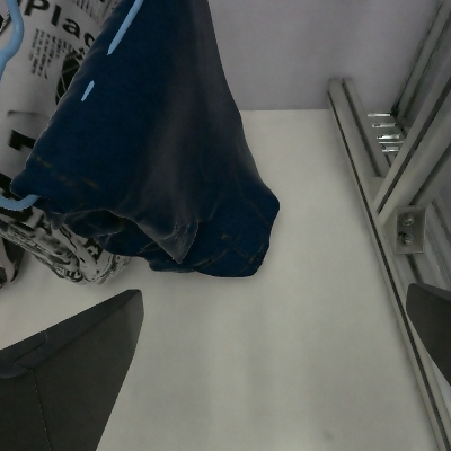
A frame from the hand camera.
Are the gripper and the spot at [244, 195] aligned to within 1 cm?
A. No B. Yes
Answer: A
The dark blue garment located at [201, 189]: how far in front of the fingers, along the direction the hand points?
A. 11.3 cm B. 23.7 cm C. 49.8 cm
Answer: B
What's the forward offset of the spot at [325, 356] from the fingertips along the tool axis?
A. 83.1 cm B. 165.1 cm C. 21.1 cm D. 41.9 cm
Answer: C
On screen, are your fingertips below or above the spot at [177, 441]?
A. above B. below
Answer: A
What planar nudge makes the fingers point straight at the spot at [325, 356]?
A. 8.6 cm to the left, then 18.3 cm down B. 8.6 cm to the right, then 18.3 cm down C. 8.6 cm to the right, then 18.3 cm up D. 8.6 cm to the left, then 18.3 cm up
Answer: B
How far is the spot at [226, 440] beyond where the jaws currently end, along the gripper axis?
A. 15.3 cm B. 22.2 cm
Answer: A
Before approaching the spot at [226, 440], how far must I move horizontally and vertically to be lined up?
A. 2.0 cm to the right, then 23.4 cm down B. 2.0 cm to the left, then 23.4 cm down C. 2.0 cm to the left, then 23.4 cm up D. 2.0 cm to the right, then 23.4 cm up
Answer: B
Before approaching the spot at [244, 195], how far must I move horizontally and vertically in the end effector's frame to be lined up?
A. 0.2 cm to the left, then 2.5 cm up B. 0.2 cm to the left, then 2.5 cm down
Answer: B
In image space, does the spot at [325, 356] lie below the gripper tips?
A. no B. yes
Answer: B
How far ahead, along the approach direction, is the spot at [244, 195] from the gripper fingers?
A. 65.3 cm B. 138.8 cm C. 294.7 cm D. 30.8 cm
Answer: D
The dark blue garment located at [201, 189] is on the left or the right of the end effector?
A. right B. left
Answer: B
